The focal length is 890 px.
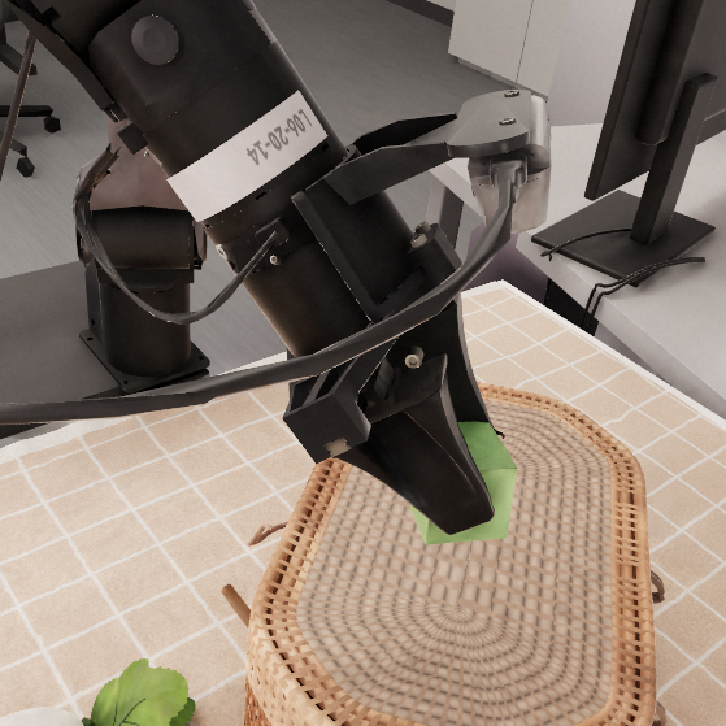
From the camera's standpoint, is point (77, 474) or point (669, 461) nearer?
point (77, 474)

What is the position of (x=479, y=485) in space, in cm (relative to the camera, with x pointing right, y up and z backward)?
(4.2, -4.4, -32.2)

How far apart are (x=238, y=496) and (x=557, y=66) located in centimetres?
124.2

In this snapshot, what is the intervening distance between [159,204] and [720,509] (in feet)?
1.61

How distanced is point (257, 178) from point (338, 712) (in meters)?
0.20

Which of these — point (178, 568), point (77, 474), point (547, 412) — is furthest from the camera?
point (77, 474)

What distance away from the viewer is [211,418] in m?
0.72

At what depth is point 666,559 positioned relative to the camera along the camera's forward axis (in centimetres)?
64.1

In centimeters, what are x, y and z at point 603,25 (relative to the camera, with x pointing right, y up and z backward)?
(40.9, 57.5, -151.9)

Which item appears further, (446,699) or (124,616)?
(124,616)

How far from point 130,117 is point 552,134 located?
1.17m

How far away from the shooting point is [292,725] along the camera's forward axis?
0.34m

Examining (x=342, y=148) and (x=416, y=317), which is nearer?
(x=416, y=317)

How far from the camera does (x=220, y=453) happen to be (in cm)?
68.4

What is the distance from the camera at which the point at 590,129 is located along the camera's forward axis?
1398mm

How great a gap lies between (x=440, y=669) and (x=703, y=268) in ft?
2.65

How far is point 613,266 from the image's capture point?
99.7 cm

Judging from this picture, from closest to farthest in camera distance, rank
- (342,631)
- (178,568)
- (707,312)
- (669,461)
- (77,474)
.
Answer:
(342,631), (178,568), (77,474), (669,461), (707,312)

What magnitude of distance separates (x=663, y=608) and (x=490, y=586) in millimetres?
256

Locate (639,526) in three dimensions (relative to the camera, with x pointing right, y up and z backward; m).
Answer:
(0.140, -0.083, -0.448)

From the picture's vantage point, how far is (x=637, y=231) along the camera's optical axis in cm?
105.0

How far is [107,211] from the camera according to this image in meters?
0.67

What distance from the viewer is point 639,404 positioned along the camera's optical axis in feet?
2.61
